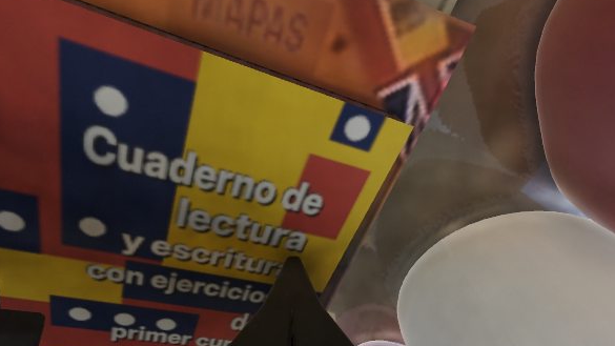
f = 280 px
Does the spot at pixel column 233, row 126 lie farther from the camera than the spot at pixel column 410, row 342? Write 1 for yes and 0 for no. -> 0
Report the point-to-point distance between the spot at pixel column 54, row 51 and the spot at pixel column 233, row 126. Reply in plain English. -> Looks like 0.045 m.
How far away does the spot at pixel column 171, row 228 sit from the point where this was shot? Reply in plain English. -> I'd estimate 0.092 m.
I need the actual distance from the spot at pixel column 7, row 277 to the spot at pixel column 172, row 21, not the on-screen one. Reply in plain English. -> 0.104 m
